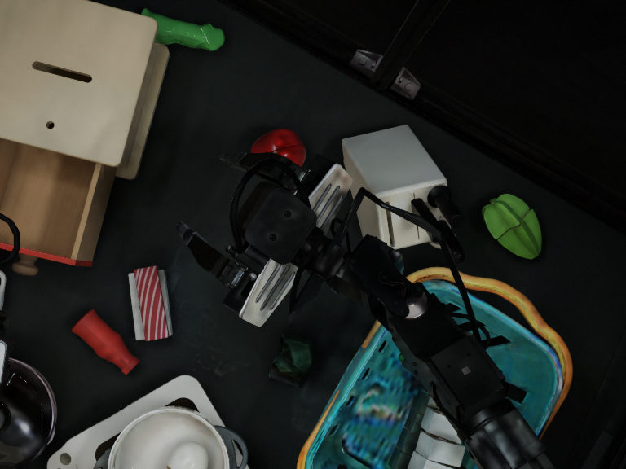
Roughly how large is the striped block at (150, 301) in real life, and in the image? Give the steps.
Physical size ≈ 7.6 cm
Edge pixels: (145, 267), (157, 339)
Size in the image = √((157 - 145)² + (339 - 267)²) = 73 px
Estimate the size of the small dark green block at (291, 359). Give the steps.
Physical size ≈ 5.3 cm
Edge pixels: (285, 382), (299, 336)
Size in the image = √((299 - 285)² + (382 - 336)²) = 48 px
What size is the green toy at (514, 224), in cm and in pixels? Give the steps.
Physical size ≈ 7.6 cm
Edge pixels: (489, 202), (541, 248)
Size in the image = √((541 - 489)² + (248 - 202)²) = 69 px
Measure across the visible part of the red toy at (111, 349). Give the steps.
Physical size ≈ 7.4 cm
Edge pixels: (80, 318), (131, 369)
Size in the image = √((131 - 80)² + (369 - 318)²) = 72 px
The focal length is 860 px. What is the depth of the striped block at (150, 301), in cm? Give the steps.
Depth = focal length · physical size / size in the image = 860 · 7.6 / 73 = 89.5 cm
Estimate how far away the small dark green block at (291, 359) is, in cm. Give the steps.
Depth = focal length · physical size / size in the image = 860 · 5.3 / 48 = 95.0 cm
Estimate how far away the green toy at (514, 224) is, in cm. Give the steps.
Depth = focal length · physical size / size in the image = 860 · 7.6 / 69 = 94.7 cm
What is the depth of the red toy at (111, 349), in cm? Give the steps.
Depth = focal length · physical size / size in the image = 860 · 7.4 / 72 = 88.4 cm
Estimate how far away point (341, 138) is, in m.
0.943
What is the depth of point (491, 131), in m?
0.959
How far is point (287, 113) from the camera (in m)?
0.940
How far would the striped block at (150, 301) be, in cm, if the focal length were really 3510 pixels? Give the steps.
Depth = focal length · physical size / size in the image = 3510 · 7.6 / 73 = 365.4 cm
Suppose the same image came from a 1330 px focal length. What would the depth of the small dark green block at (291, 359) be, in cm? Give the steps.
Depth = focal length · physical size / size in the image = 1330 · 5.3 / 48 = 146.9 cm
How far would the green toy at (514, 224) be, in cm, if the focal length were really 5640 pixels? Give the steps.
Depth = focal length · physical size / size in the image = 5640 · 7.6 / 69 = 621.2 cm
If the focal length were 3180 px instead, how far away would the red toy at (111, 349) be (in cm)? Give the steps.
Depth = focal length · physical size / size in the image = 3180 · 7.4 / 72 = 326.8 cm
